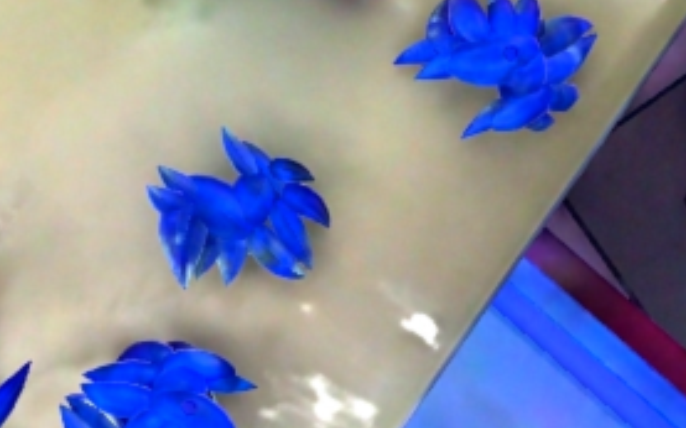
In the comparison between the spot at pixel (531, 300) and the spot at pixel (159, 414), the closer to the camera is the spot at pixel (159, 414).
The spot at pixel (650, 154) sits 1369 millimeters from the camera.
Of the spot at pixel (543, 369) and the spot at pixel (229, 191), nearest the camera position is the spot at pixel (229, 191).
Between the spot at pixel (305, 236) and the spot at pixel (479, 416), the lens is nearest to the spot at pixel (305, 236).
